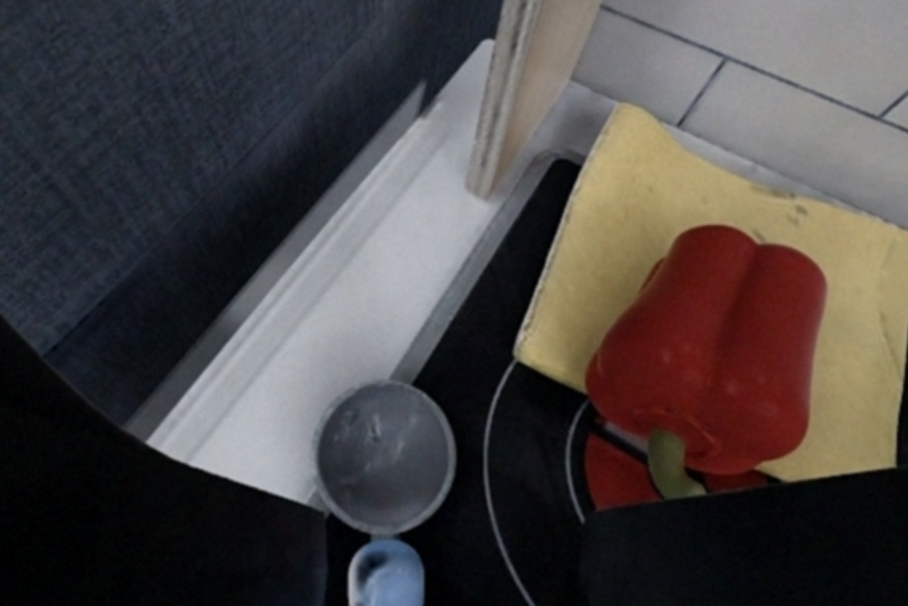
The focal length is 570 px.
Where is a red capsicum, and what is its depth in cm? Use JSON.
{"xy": [751, 396], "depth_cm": 11.9}
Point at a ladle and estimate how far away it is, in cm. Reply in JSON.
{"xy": [378, 466], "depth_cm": 15.8}
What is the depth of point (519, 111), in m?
0.176
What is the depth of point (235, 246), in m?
0.320
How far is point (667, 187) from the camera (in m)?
0.195
